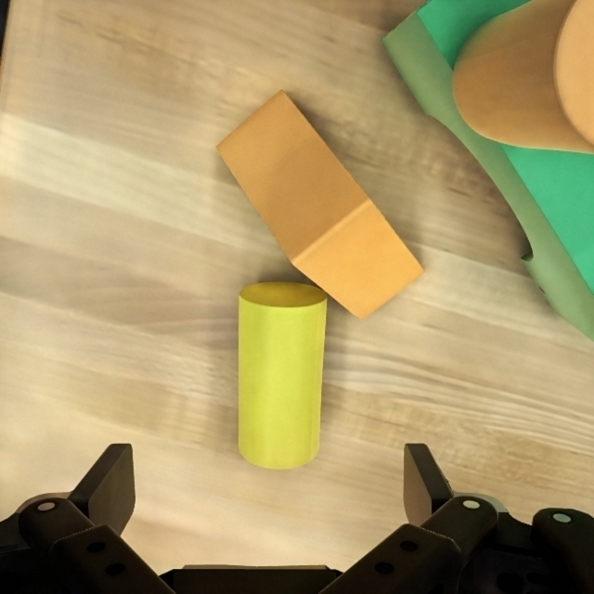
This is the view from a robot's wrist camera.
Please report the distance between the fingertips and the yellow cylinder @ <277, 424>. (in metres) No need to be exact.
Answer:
0.06 meters.
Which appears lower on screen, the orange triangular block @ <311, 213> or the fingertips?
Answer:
The fingertips.
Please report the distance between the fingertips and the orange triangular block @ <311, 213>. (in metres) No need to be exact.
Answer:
0.09 meters.
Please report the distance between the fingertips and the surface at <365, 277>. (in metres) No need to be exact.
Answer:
0.09 meters.
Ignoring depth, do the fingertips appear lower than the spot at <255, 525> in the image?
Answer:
No.
